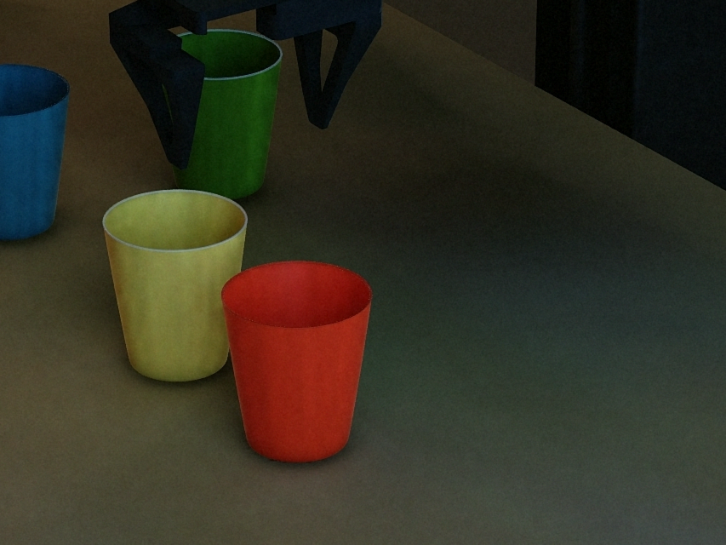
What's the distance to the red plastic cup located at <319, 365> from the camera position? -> 180 cm.
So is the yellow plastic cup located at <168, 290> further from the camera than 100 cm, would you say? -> Yes
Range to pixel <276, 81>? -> Roughly 210 cm from the viewpoint.
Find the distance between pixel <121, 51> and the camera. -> 189 cm from the camera.
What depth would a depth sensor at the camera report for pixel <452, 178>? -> Approximately 216 cm.
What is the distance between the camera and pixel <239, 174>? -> Around 211 cm.
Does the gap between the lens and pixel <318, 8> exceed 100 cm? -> Yes
